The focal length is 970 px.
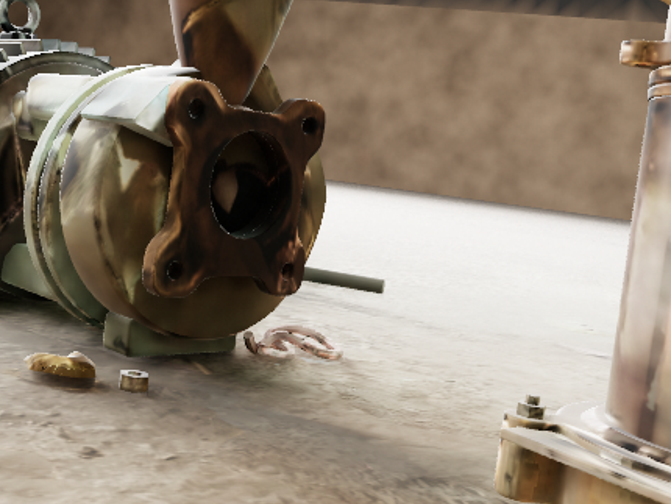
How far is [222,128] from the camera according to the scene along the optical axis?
2.395ft

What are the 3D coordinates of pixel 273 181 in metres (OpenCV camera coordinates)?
(-0.052, -0.058, 0.807)

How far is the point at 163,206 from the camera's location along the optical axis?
0.738 meters

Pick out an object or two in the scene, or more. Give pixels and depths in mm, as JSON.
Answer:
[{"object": "large green pump motor", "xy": [203, 219], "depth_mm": 731}, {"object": "dark rod", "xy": [336, 281], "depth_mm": 1396}, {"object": "golden-brown flake", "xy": [61, 364], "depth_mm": 655}]

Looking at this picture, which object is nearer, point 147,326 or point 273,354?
point 147,326

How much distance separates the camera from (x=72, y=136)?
76.5 centimetres

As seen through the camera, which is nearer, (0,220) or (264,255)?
(264,255)

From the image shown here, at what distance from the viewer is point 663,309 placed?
1.384 feet

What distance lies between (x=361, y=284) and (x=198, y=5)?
2.317 ft

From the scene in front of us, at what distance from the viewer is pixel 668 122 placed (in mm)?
427

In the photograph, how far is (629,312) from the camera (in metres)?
0.443

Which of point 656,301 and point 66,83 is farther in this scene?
point 66,83

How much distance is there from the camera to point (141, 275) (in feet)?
2.437

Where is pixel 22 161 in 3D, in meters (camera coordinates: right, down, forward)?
(-0.296, -0.085, 0.893)

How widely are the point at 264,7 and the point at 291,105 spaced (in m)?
0.083

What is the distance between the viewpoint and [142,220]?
73.1cm

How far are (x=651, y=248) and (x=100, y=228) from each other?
0.418 m

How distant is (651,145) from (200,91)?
1.199 ft
